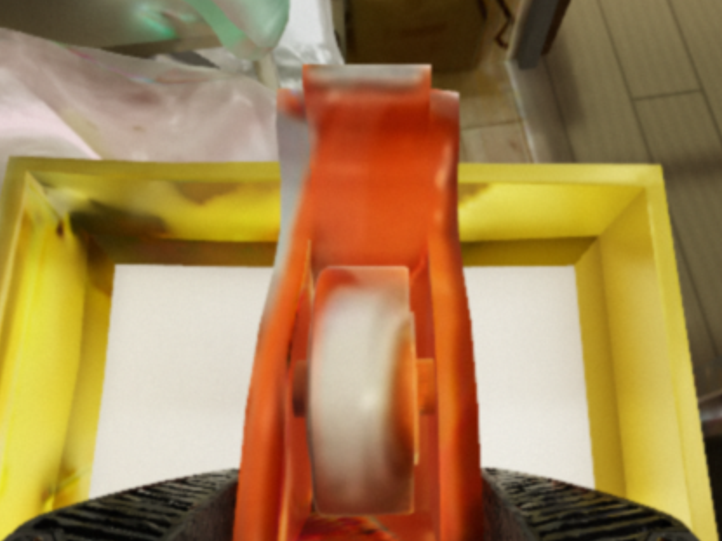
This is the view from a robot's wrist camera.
Prompt: Compare the depth of the orange tape dispenser @ (317,446) and point (296,468). Which is farther? Tell me briefly.
Response: Point (296,468).

Prompt: Note to self: check how much farther point (0,72) is from the camera than point (211,496). A rough figure will do. Tell me briefly.
Response: 39 cm farther.

Prompt: Point (202,56) is how far from the camera? A rough figure will do. Tell me briefly.
Response: 80 cm, roughly.

Prompt: How far back from the lens is point (267,460)? A rough figure will do. Tell me briefly.
Response: Somewhere near 12 cm.

